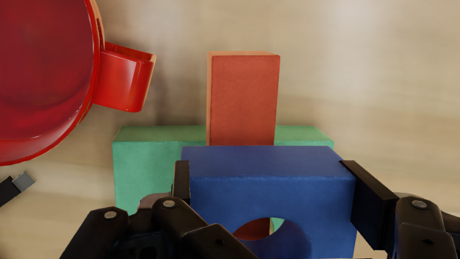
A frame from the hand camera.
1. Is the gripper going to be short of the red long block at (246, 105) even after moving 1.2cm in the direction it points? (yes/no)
Yes.
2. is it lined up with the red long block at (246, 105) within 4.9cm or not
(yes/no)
Yes.
